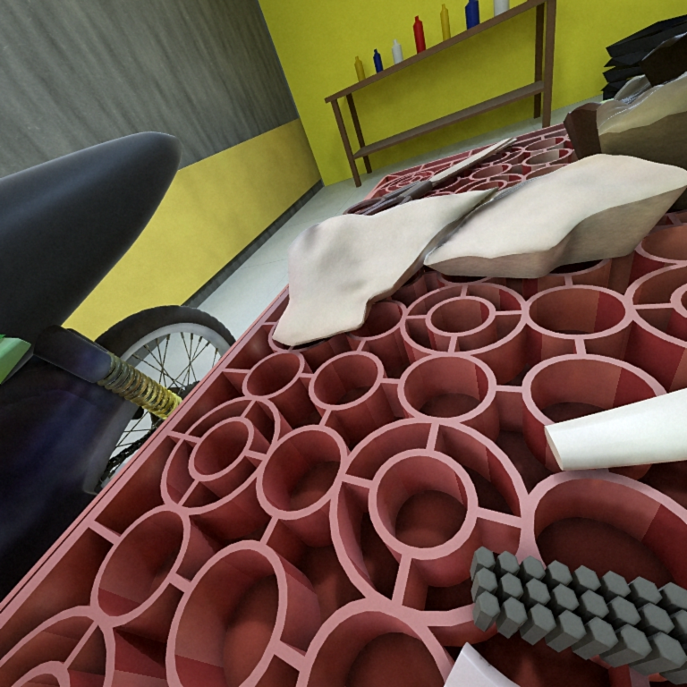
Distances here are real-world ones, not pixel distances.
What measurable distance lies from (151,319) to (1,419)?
1.038ft

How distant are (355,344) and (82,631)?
123 millimetres

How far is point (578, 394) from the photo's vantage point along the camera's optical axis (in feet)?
0.31

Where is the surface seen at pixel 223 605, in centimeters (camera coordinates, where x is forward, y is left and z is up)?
(8.2, 3.3, -7.1)

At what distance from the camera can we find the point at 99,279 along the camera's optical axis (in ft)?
1.69

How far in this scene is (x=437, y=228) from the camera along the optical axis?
0.486ft

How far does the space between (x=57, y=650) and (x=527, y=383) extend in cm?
15.2

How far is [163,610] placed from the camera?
0.08 meters

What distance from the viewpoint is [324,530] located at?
0.279 feet

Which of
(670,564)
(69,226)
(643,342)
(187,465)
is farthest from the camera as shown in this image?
(69,226)

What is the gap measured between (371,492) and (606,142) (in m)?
0.16

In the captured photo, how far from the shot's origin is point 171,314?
0.71 m

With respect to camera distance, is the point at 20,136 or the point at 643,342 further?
the point at 20,136

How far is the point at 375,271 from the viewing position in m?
0.14

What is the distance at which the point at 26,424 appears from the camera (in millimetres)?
412

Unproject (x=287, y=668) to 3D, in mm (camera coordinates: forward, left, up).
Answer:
(64, 12, -69)

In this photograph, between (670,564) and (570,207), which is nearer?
(670,564)
